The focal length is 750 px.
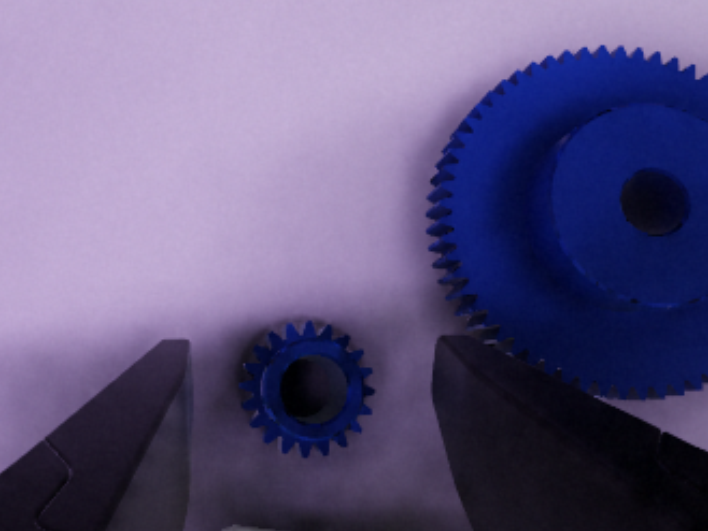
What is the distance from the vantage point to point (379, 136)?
0.145 meters

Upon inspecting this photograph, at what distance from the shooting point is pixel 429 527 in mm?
135

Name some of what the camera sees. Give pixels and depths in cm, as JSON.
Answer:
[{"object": "small blue gear", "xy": [315, 345], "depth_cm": 11.6}, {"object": "large blue gear", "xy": [573, 226], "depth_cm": 12.7}]

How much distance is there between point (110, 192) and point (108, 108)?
1.7 centimetres

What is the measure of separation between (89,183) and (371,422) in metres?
0.068

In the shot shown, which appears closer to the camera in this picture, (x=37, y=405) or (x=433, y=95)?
(x=37, y=405)

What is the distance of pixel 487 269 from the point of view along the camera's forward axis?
0.134 meters

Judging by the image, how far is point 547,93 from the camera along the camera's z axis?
0.141 meters

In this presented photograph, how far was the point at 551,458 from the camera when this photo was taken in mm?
79

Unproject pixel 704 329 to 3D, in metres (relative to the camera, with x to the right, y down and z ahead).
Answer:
(0.057, 0.011, 0.139)

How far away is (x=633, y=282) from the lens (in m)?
0.127

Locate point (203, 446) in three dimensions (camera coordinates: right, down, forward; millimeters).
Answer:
(-27, 32, 131)

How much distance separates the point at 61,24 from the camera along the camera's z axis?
13.8 centimetres

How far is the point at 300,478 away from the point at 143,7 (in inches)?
3.70

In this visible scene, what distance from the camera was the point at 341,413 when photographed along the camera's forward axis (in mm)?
116
